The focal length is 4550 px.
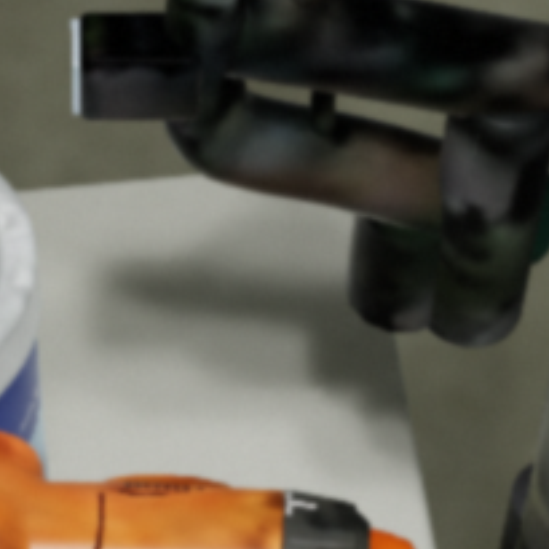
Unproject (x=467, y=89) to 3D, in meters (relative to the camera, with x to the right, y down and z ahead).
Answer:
(0.057, -0.055, 1.351)

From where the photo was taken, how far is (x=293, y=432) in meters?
1.626

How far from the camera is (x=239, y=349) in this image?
1647mm

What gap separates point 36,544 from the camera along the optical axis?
4.272ft

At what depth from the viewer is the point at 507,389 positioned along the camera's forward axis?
2.695 metres

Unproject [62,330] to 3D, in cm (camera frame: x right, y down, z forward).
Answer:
(-7.7, 2.0, 164.9)

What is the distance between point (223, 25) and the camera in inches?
52.20

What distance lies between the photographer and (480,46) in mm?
1350

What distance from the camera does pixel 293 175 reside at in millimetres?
1383

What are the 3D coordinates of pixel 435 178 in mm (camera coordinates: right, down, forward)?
(49, -30, 1401)

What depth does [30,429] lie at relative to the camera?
1461 mm

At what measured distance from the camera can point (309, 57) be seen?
4.372 ft
